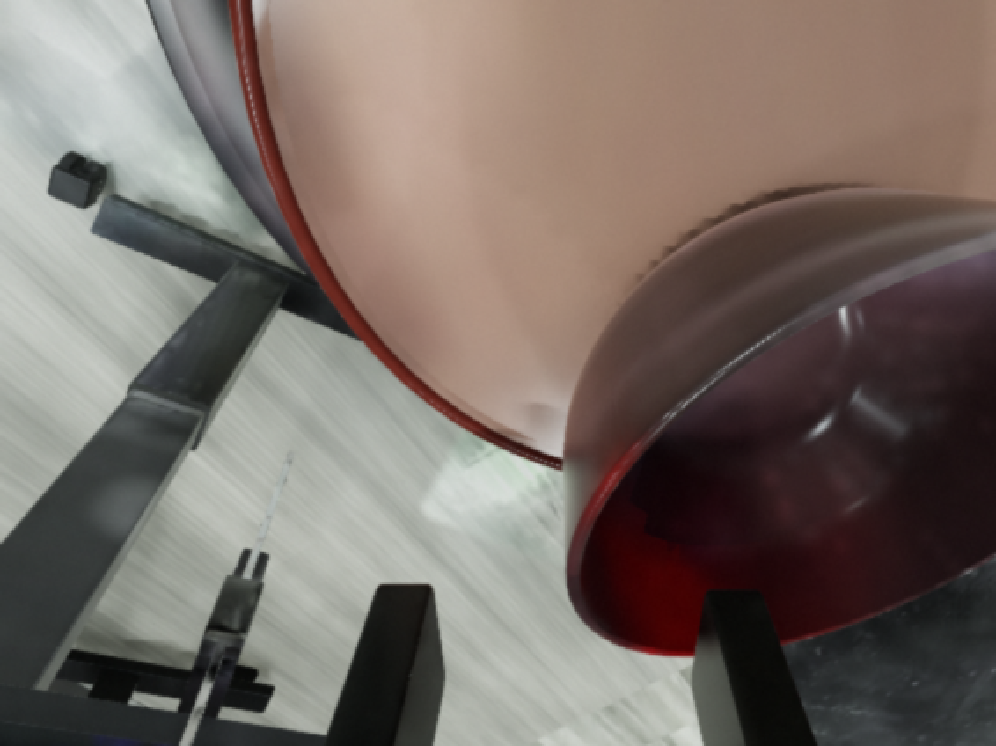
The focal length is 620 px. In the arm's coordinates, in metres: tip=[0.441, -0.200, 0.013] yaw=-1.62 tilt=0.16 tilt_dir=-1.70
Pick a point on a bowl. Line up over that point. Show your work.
Bowl: pixel (748, 416)
Spot straight below the gripper: (521, 392)
Gap right in the image ≈ 0.058 m
Gap up in the image ≈ -0.010 m
Image right, in the arm's axes = (cos(yaw), sin(yaw)) = (cos(-1.62), sin(-1.62)) = (-0.049, -0.999)
Image up, in the arm's axes = (-sin(yaw), cos(yaw)) = (0.999, -0.049)
Move = gap right × image right + gap up × image up = 0.058 × (-0.049, -0.999) + (-0.010) × (0.999, -0.049) = (-0.013, -0.057) m
Goal = tip + move = (0.441, -0.200) + (-0.013, -0.057) = (0.428, -0.257) m
Length of the move = √((-0.013)² + (-0.057)²) = 0.058 m
Already lined up (within 0.02 m)? 0.058 ≥ 0.02, so no
